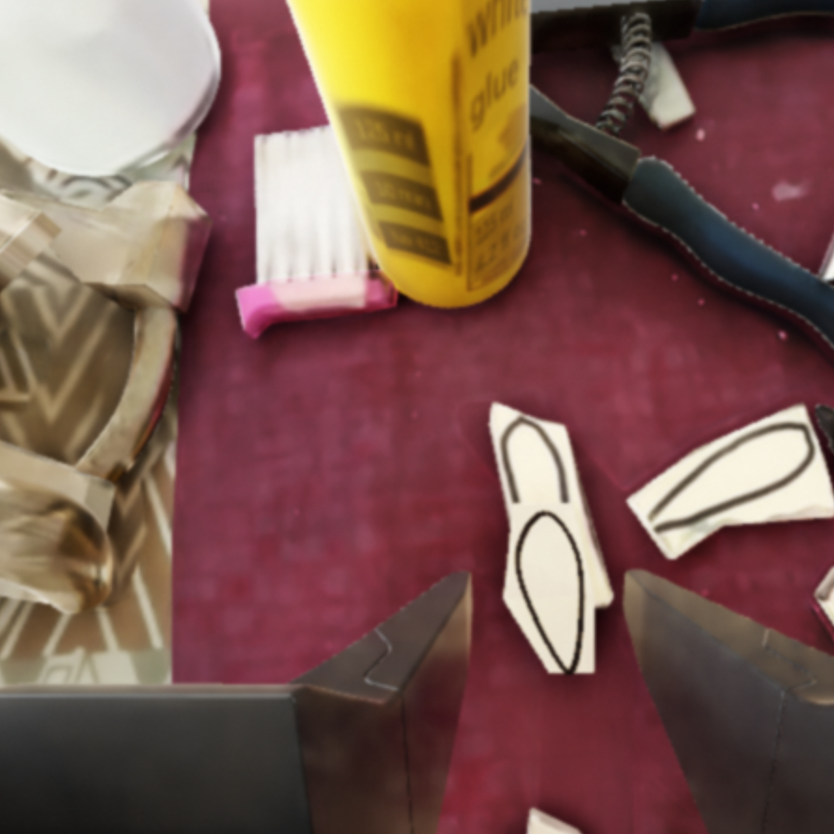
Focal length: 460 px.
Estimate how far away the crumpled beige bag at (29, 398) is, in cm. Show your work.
Physical size ≈ 10.8 cm
Opposite edges: (10, 596), (49, 200)
Size in the image = √((49 − 10)² + (596 − 200)²) = 398 px
Distance = focal length × physical size / size in the image = 460 × 10.8 / 398 = 12.5 cm
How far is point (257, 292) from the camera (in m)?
0.14
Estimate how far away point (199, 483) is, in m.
0.14
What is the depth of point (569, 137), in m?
0.13
